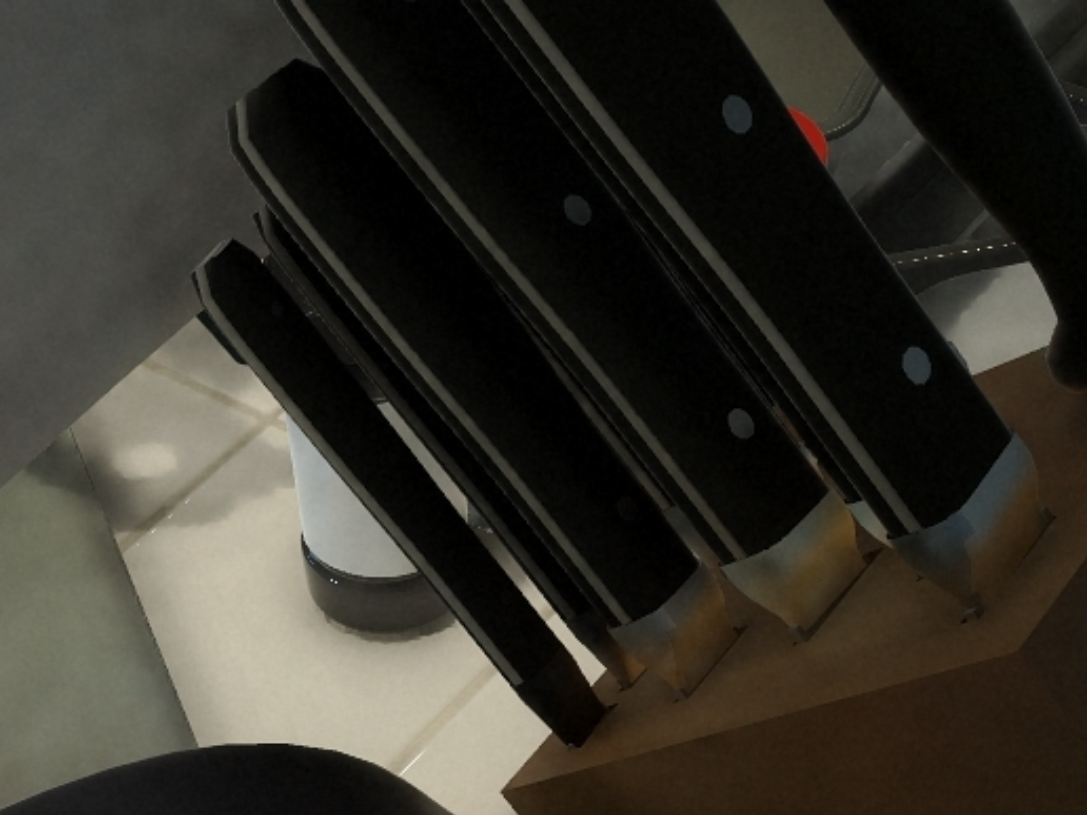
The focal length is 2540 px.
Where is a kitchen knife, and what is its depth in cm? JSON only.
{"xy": [367, 458], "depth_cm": 42.0}
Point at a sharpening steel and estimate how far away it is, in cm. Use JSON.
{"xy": [970, 118], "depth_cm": 37.7}
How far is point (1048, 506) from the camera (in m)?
0.379
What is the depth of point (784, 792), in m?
0.391
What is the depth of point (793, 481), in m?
0.399
